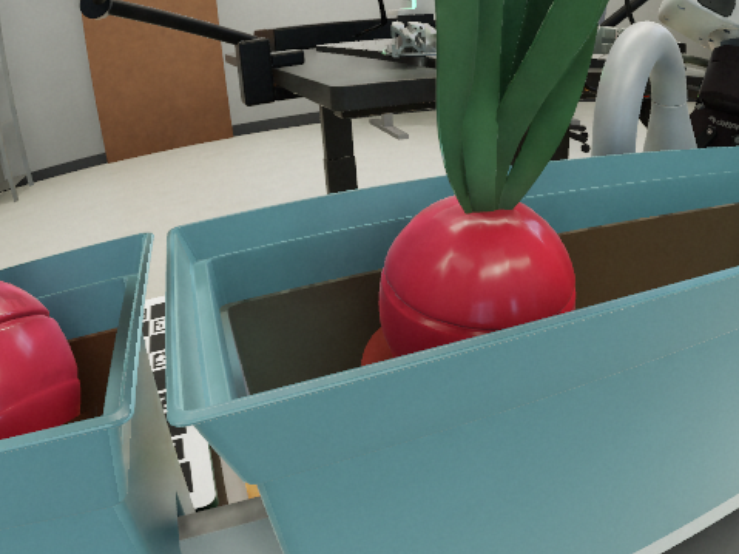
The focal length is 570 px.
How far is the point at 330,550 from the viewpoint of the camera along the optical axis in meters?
0.110

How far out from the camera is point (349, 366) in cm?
18.5

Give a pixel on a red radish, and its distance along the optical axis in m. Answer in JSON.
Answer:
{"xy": [509, 269], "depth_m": 0.117}

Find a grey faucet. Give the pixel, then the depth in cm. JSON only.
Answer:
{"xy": [637, 50], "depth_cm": 21.1}

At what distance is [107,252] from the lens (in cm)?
16.0

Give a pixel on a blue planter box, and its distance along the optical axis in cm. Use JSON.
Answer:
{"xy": [500, 520], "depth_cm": 12.6}

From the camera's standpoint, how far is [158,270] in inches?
78.12

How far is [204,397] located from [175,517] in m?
0.065

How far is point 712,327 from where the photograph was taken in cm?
11.6

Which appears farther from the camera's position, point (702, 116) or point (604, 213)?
point (702, 116)

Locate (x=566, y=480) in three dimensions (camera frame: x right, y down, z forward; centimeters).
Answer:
(4.8, 4.9, 12.8)

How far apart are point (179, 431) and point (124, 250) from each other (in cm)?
13.5

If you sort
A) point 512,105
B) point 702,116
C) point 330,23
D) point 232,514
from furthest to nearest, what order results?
point 330,23, point 702,116, point 232,514, point 512,105

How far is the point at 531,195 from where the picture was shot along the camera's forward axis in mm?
195

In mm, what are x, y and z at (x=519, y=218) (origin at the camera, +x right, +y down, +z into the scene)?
(33, -13, 124)

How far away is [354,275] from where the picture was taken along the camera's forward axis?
0.178 m

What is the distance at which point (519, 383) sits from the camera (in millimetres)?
101

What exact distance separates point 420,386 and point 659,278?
0.169 m

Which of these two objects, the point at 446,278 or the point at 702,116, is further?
the point at 702,116

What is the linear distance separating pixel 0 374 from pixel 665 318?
0.142m
